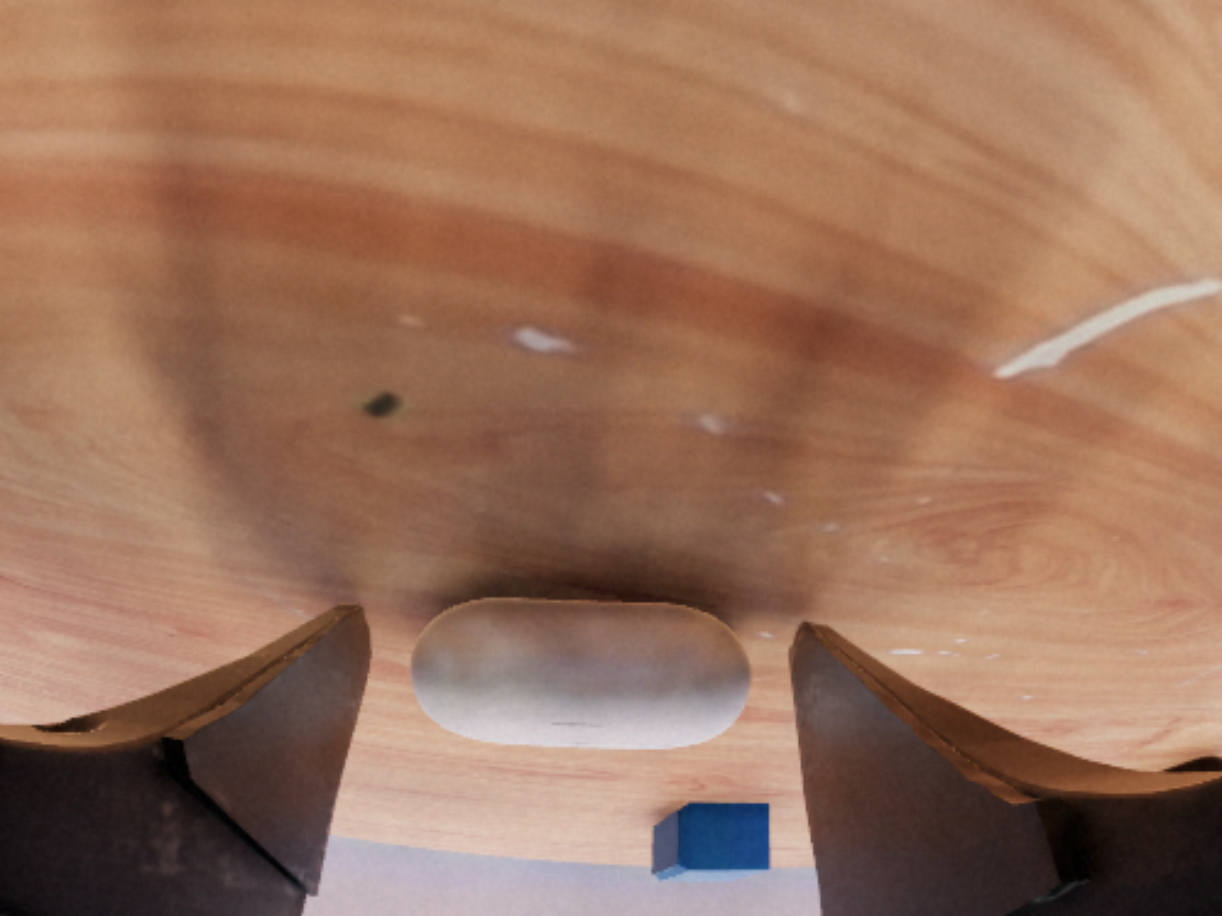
**Please estimate the real-world length of the white charging case located at (667,647), taking its longest visible dimension.
Options: 9.1 cm | 6.5 cm | 4.6 cm**
6.5 cm

**Find the real distance, not the image one, between the white charging case located at (667,647) and the blue toy brick located at (682,853).
Options: 22.6 cm | 10.8 cm | 5.1 cm | 47.6 cm**
22.6 cm

